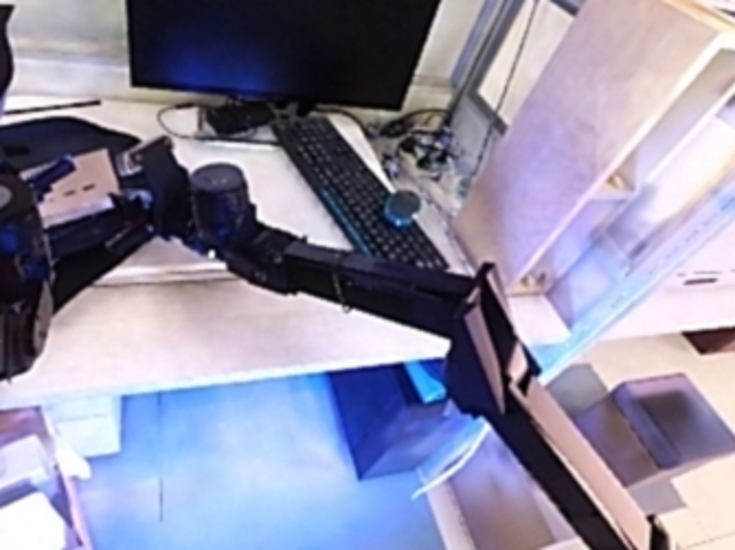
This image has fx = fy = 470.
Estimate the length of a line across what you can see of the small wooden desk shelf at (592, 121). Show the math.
Physical size ≈ 23.3 cm
Edges: (541, 73), (653, 179)
Size in pixels = √((653 - 541)² + (179 - 73)²) = 154 px
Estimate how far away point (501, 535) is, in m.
1.168
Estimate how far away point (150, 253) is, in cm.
70.2
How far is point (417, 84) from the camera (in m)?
1.101
